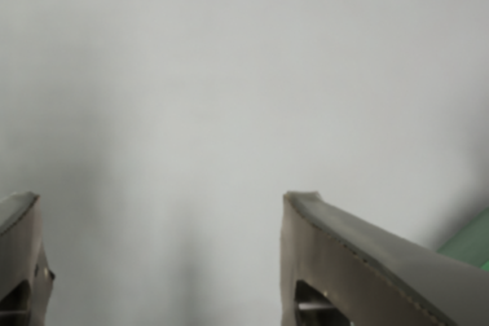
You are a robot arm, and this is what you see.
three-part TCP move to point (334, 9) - 0.05 m to the right, then 0.01 m up, then 0.10 m forward.
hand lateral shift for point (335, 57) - 0.05 m to the right.
